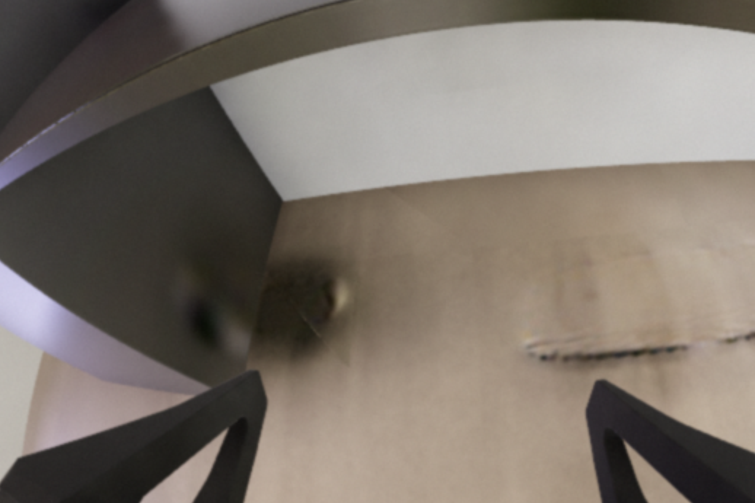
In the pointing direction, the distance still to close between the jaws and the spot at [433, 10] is 9cm.
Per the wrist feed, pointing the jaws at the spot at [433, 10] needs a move up.
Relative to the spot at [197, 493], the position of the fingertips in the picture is higher.
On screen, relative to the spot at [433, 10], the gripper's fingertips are lower.
